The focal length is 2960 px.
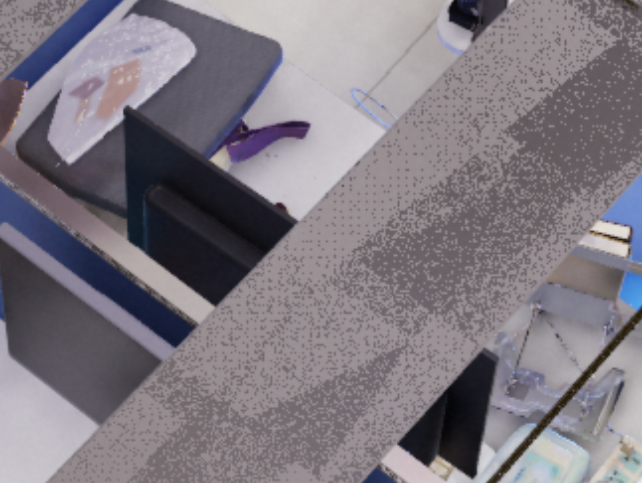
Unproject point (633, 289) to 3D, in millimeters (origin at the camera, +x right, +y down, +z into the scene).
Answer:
(542, 83, 5119)

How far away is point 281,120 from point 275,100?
0.122 ft

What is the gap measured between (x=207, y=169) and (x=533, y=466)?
689 millimetres

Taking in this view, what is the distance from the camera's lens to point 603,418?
4266mm

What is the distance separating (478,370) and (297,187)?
0.755 m

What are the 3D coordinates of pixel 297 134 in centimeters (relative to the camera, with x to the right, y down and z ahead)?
(-3.6, -16.4, 452.0)

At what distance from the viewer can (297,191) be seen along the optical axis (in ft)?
14.707

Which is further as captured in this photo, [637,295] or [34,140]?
[637,295]

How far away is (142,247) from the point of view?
4.222m

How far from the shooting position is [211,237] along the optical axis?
3.972 m

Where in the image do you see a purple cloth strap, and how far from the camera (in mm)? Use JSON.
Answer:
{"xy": [279, 132], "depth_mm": 4510}

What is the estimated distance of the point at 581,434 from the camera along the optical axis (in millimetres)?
4235

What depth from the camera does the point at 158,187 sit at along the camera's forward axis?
13.140 ft

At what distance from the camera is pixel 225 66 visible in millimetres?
4503

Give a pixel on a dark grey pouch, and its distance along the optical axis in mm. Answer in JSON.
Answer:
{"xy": [229, 72], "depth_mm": 4495}

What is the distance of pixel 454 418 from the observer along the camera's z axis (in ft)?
13.010

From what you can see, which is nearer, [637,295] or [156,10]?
[156,10]

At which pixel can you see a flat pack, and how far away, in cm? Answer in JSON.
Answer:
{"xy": [144, 54], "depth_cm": 450.9}

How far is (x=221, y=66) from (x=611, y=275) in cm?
70.5

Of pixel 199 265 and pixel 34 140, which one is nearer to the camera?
pixel 199 265
